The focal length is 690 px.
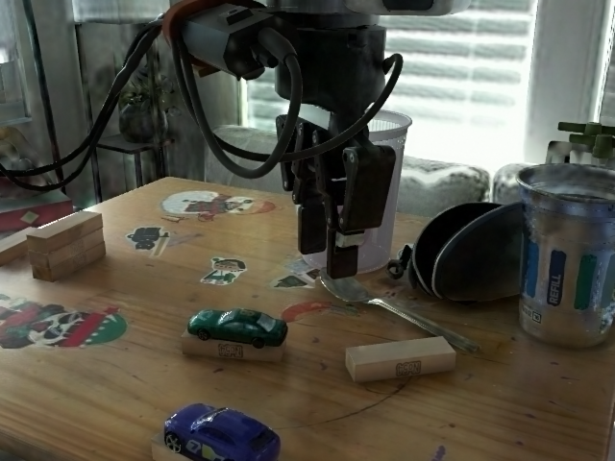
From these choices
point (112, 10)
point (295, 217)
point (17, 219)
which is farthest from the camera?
point (112, 10)

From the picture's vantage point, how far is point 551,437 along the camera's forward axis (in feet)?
1.40

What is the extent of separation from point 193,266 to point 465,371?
0.29 metres

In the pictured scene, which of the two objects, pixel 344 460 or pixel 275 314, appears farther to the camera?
pixel 275 314

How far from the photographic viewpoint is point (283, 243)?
0.73 meters

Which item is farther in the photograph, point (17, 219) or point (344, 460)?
point (17, 219)

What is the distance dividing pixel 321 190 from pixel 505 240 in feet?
0.61

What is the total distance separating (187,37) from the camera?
0.42 meters

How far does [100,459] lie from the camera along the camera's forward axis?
1.341 feet

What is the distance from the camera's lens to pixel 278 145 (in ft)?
1.07

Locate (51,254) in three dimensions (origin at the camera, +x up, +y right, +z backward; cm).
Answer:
(-2.1, -23.3, -63.0)

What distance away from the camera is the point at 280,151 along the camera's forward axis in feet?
1.07

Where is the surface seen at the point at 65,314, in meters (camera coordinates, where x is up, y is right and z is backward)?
(-0.070, -0.203, -0.581)

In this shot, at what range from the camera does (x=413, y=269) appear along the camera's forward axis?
60.8cm

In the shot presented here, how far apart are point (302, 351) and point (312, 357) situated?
11 mm

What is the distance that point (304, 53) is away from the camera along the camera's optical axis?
1.433 feet

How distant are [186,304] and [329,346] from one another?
5.50 inches
